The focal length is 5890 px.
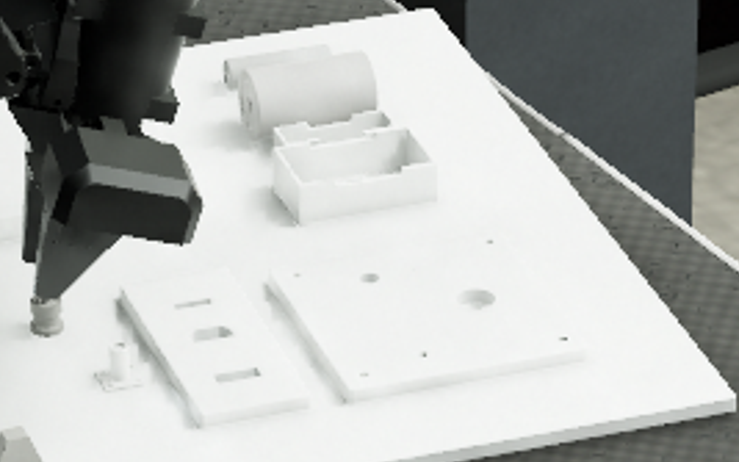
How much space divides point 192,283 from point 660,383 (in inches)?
8.42

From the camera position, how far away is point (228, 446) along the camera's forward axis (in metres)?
2.465

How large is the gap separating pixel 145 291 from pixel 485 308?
14.9 centimetres

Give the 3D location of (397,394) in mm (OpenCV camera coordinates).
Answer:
(12, 69, 2499)

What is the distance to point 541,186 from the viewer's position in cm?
266.1

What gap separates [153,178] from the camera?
2.421m

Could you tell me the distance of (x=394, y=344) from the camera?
99.34 inches

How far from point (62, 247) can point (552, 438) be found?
22.4 centimetres

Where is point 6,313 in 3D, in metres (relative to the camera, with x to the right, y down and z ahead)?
(-0.158, 0.036, 2.562)

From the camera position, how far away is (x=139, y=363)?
2.525 metres

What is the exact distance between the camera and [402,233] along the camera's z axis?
262.4 cm

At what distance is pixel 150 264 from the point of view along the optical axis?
8.530 feet

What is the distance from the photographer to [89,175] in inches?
94.94
